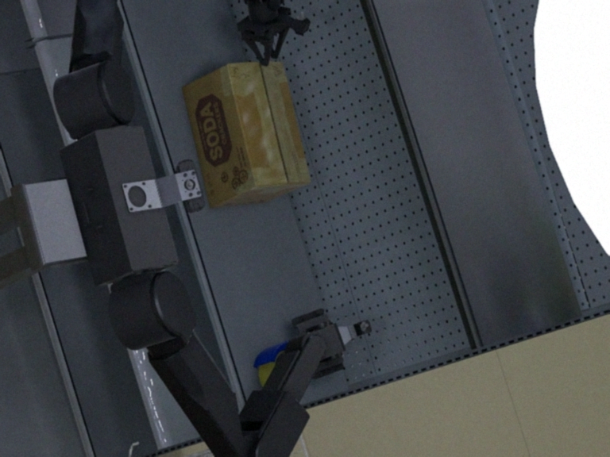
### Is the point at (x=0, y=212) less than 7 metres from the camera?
yes

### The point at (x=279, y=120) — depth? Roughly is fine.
4.5 metres

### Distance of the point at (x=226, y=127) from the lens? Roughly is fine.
4.4 metres

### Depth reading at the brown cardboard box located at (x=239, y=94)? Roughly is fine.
4.4 metres

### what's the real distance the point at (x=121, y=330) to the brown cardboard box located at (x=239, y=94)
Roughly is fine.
0.7 metres

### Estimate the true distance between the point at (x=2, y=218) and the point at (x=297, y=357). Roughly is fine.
0.6 metres

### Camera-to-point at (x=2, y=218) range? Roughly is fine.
4.0 metres

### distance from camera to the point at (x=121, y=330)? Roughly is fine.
4.0 metres

